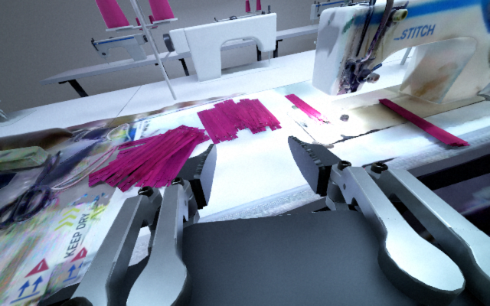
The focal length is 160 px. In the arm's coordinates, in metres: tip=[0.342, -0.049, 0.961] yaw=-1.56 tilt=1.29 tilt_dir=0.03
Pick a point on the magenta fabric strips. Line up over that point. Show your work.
Magenta fabric strips: pixel (433, 130)
Going straight down, the gripper lands at: (270, 292)
Offset right in the picture: about 0.395 m
Offset up in the picture: about 0.147 m
Picture right, in the arm's axes = (cos(yaw), sin(yaw)) = (cos(-1.56), sin(-1.56)) = (0.011, -1.000)
Picture up, in the arm's axes = (-sin(yaw), cos(yaw)) = (1.000, 0.011)
Move = offset right * picture right + offset up * picture up = 0.395 * (0.011, -1.000) + 0.147 * (1.000, 0.011) = (0.151, -0.393) m
Goal = tip + move = (0.342, -0.049) + (0.151, -0.393) = (0.493, -0.442) m
Length of the move = sqrt(0.151^2 + (-0.393)^2) = 0.421 m
Lined up already (within 0.02 m)? 0.421 >= 0.02, so no
